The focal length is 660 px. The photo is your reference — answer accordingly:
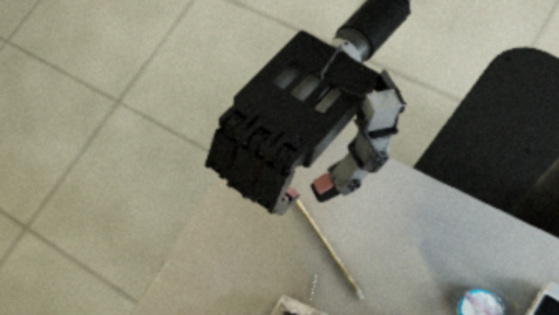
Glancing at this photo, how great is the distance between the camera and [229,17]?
197.5 cm

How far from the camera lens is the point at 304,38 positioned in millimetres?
778

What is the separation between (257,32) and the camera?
6.400 feet

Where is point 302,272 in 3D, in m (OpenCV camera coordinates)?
(0.028, 0.155, 0.897)

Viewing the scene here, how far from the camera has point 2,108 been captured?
1.876m

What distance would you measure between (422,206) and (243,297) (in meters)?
0.270

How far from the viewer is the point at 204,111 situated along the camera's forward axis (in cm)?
185.2

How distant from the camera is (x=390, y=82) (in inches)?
29.34

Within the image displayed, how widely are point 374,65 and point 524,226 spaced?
103.6 centimetres

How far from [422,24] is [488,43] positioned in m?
0.179

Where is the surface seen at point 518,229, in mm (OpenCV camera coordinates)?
(301, 94, 917)

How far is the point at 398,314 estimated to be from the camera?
0.875 m

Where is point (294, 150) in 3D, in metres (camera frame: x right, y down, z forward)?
(0.013, -0.008, 0.700)

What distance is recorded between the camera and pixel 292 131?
708 mm

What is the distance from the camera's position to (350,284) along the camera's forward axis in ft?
2.908

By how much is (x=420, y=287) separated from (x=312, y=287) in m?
0.135
